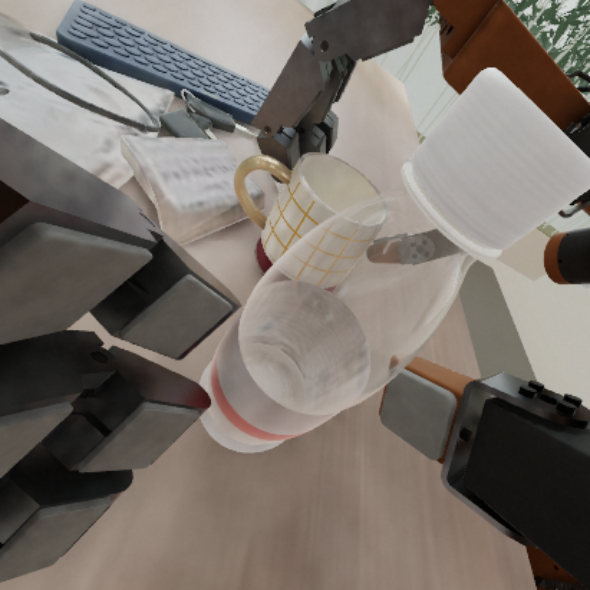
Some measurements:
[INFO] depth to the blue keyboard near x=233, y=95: 390 millimeters
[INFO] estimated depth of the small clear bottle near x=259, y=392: 96 millimeters
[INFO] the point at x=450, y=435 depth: 78 millimeters
